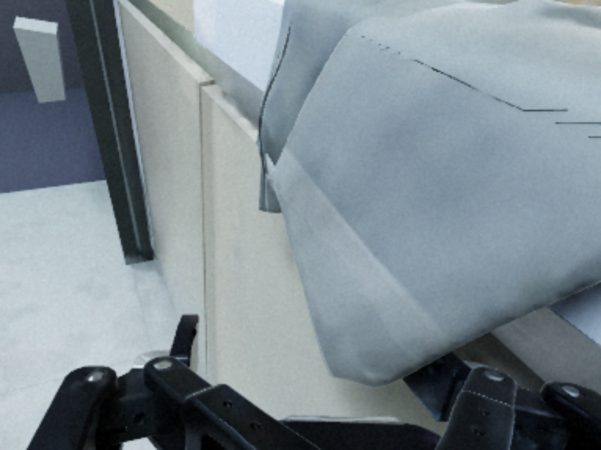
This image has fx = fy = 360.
Tell me: the spot at pixel (206, 406) or the spot at pixel (214, 115), which is nearer the camera?
=> the spot at pixel (206, 406)
The spot at pixel (215, 193) — depth (cm)? A rough figure will do.
=> approximately 43 cm
If I drew a straight line from the spot at pixel (214, 115) to the spot at pixel (215, 193), how long would it be (cm)? A rough figure will do.
=> approximately 8 cm
How far back from the lens is the spot at pixel (455, 364) (cm)? A rough figure will do.
=> approximately 12 cm
How far does the spot at pixel (523, 272) lie from the point of view of this shot (cm)? A rough figure will do.
=> approximately 10 cm
Work out how far the spot at pixel (396, 308) is from the spot at pixel (455, 364). Report lengths in cm. A rough figure will do.
=> approximately 3 cm
closer to camera: the spot at pixel (396, 308) or the spot at pixel (214, 325)?
=> the spot at pixel (396, 308)
